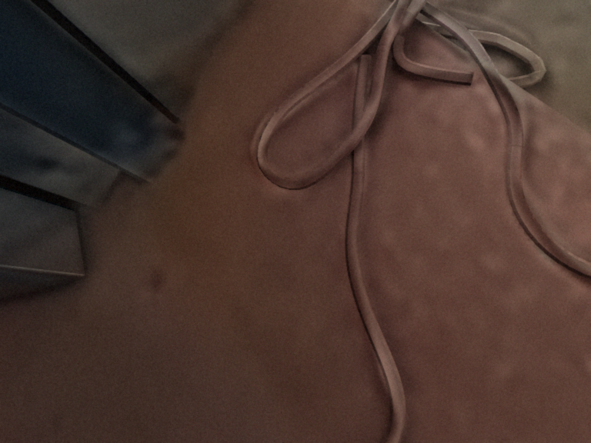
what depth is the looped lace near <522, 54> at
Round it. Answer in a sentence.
The looped lace near <522, 54> has a depth from the camera of 20cm.
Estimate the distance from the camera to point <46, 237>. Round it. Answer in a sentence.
The camera is separated from point <46, 237> by 19cm.
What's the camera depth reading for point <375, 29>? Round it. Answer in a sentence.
Point <375, 29> sits 20cm from the camera.
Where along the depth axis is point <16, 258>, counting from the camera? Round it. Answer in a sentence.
The picture puts point <16, 258> at a depth of 17cm.
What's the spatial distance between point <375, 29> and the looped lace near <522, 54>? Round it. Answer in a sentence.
The looped lace near <522, 54> lies at a distance from point <375, 29> of about 8cm.
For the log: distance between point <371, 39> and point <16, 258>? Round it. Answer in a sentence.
Point <16, 258> lies at a distance from point <371, 39> of about 21cm.
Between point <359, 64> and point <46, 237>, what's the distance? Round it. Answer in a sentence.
The estimated distance from point <46, 237> to point <359, 64> is 19cm.
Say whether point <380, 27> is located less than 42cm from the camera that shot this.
Yes
